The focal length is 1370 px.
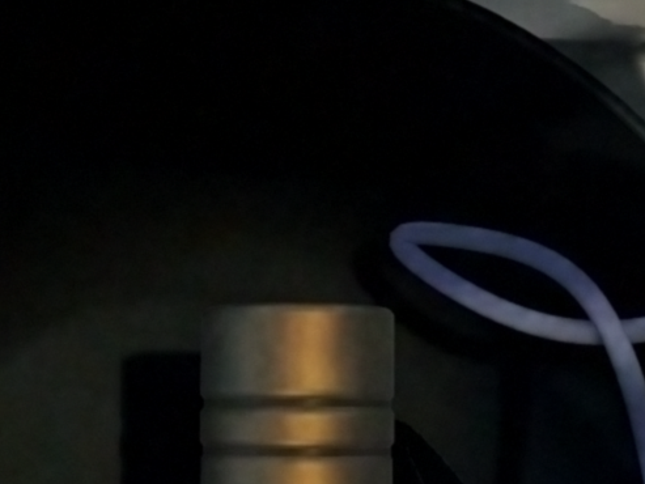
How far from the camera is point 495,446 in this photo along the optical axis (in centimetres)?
23.7

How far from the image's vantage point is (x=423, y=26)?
189mm

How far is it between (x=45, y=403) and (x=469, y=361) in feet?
0.237

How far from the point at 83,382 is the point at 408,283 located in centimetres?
5.7

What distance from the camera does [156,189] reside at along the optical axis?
0.223 metres

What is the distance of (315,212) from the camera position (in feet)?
0.754

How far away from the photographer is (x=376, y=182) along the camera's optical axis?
0.224 meters

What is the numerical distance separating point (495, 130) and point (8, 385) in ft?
0.289

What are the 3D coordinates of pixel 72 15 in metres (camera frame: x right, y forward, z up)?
(-0.033, 0.180, 0.030)

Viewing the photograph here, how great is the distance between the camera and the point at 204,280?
0.762 feet

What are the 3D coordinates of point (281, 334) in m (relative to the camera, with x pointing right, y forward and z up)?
(-0.005, 0.161, -0.011)

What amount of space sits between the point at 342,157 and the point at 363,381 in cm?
6.6

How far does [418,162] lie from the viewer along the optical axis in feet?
0.717

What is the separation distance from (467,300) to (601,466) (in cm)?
4.2

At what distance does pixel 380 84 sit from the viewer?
0.205 m

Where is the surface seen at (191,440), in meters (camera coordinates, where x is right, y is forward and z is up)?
(-0.022, 0.230, -0.033)

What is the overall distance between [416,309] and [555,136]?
48 mm

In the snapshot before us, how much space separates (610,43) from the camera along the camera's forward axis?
0.869ft
